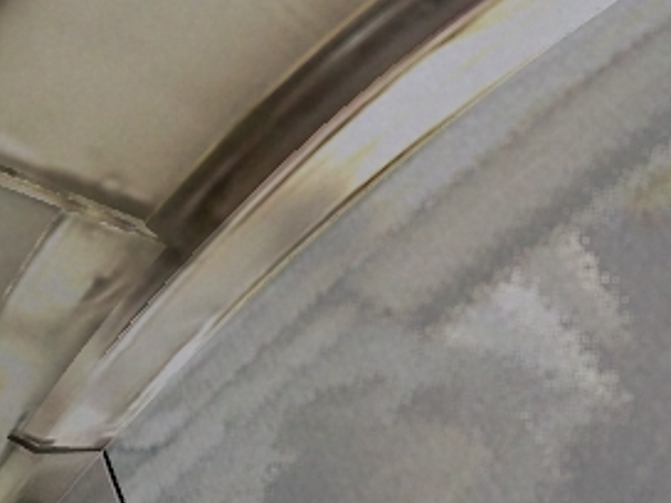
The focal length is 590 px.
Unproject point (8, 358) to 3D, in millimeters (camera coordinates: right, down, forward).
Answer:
(-122, 33, 194)

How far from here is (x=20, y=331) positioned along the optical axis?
0.618 feet

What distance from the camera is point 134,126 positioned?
0.165 metres

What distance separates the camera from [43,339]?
0.647 feet

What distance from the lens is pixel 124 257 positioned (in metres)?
0.190

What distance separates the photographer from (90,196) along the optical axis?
175 mm

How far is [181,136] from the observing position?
0.579 ft

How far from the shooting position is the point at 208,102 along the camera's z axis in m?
0.172

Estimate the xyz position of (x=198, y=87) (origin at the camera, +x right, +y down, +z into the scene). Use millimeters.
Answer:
(-41, -48, 166)

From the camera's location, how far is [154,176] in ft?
0.599

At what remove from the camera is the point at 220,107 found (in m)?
0.175

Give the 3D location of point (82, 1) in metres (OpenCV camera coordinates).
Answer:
(-0.063, -0.062, 0.129)
